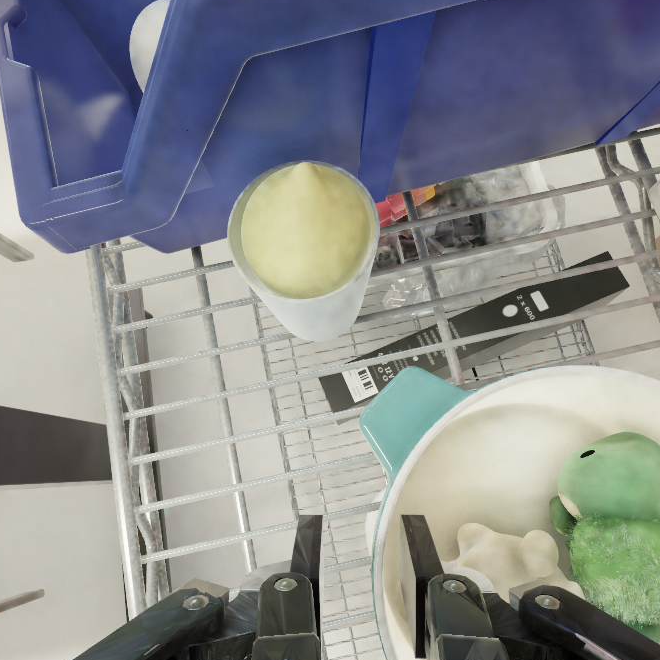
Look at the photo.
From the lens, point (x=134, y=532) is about 0.196 m away.
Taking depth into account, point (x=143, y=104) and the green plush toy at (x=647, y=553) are 0.205 m apart.
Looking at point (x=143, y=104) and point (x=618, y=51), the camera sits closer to point (x=143, y=104).
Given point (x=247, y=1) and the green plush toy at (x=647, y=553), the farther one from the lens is the green plush toy at (x=647, y=553).
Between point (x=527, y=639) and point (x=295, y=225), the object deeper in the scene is point (x=295, y=225).
